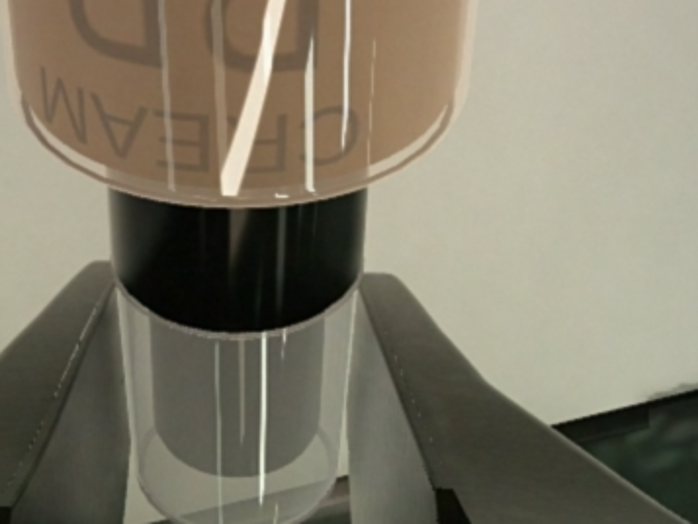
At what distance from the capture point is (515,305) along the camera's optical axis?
10.02 inches

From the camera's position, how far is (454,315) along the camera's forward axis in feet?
0.84

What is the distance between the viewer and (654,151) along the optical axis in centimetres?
23.5

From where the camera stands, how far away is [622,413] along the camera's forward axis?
10.89 inches

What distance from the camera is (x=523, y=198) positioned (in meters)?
0.24

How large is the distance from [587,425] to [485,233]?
2.10 inches

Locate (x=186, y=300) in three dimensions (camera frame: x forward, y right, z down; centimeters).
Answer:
(11.7, -1.3, 0.3)

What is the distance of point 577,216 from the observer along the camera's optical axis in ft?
0.80

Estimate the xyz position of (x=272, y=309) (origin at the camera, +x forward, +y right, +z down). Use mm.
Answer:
(118, -6, 4)

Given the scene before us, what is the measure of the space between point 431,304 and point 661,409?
4.9 centimetres

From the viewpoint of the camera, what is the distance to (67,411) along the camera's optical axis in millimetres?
103

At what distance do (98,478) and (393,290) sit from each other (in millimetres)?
34

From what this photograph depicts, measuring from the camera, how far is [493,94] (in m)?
0.23

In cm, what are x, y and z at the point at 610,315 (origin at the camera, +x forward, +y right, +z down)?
(25.7, 4.5, 0.9)

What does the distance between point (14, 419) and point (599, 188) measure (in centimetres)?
15.6

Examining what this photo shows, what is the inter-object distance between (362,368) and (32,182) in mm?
117

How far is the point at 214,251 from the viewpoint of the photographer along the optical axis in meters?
0.11

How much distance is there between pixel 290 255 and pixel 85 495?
2.6cm
